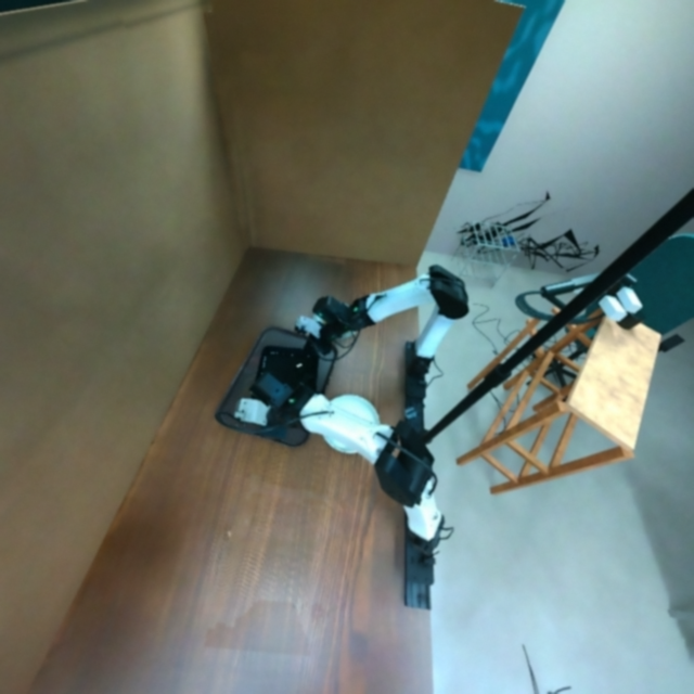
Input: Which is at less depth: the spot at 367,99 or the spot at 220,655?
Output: The spot at 220,655.
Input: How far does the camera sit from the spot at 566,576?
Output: 144.7 centimetres.
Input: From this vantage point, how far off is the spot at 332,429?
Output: 53.5 centimetres.
